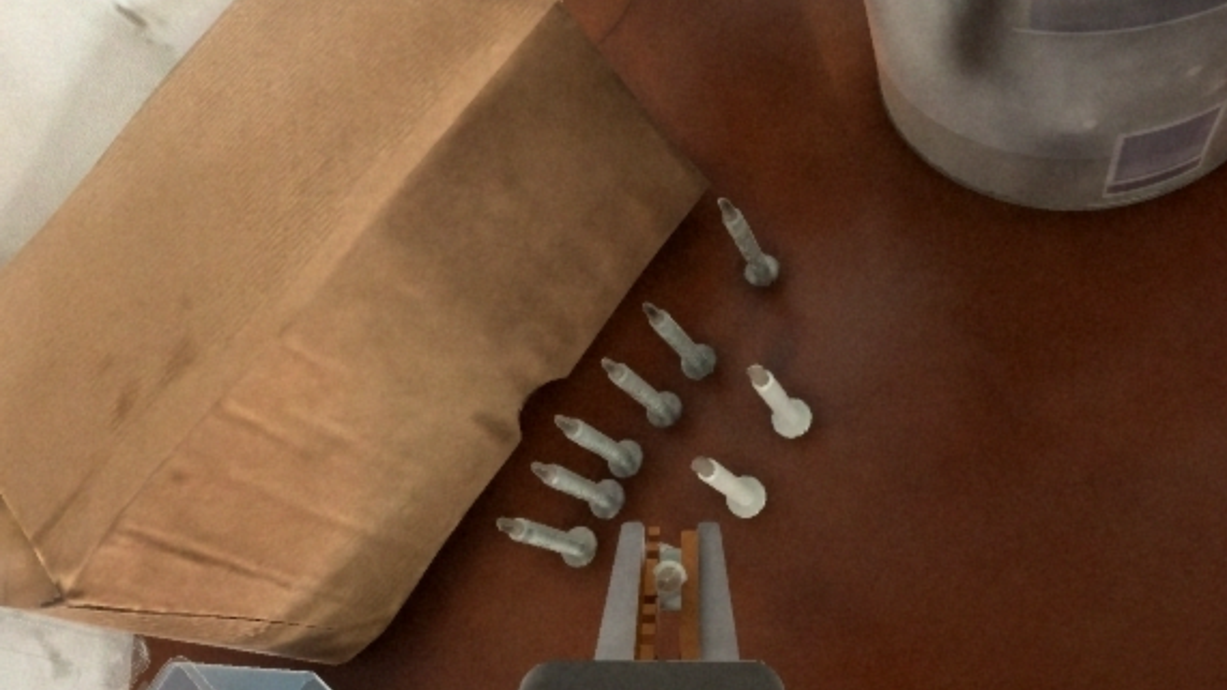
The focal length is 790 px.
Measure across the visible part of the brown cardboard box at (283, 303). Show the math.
True span ≈ 17.2 cm
Edges: (94, 165), (502, 464)
Span in pixels = sqrt((502 - 94)^2 + (464 - 165)^2) = 506 px
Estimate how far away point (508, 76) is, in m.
0.23
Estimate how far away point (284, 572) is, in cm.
23.9
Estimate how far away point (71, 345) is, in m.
0.24
